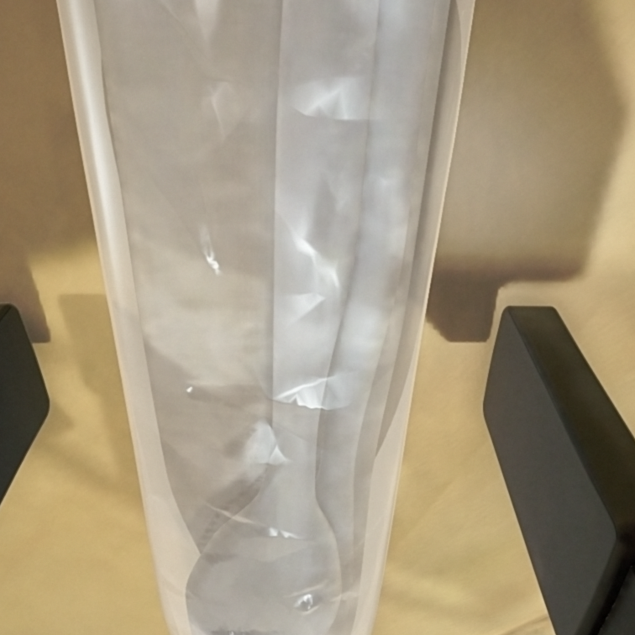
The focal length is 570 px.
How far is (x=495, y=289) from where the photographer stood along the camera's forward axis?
9.4cm

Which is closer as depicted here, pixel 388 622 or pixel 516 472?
pixel 516 472

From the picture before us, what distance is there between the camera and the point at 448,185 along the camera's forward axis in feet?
0.27

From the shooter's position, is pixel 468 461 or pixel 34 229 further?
pixel 468 461

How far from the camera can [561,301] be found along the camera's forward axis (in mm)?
96

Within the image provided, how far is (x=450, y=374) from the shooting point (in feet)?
0.34

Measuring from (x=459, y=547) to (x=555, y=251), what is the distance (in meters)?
0.08

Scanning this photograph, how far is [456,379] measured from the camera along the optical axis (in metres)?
0.10

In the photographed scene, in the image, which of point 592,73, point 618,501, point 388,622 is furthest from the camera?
point 388,622

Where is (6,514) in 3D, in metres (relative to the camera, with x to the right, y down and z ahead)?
(-0.068, 0.043, 0.127)

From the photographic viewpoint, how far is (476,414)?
11.1 cm

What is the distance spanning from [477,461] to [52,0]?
0.353 feet

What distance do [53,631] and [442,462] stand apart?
11.5cm

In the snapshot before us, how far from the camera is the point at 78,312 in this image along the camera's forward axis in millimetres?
96

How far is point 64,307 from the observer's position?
3.76 inches

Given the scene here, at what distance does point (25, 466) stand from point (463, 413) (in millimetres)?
89

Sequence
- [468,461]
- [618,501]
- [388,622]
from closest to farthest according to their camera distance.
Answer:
[618,501] → [468,461] → [388,622]

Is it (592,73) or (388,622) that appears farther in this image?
(388,622)

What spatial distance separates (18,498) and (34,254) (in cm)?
6.3

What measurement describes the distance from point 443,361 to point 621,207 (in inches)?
1.50

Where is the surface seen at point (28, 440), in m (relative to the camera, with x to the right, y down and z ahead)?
(-0.043, 0.018, 0.085)

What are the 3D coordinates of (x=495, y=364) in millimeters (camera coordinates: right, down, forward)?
(26, 7, 84)

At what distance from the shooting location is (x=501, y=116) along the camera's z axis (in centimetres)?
7.8
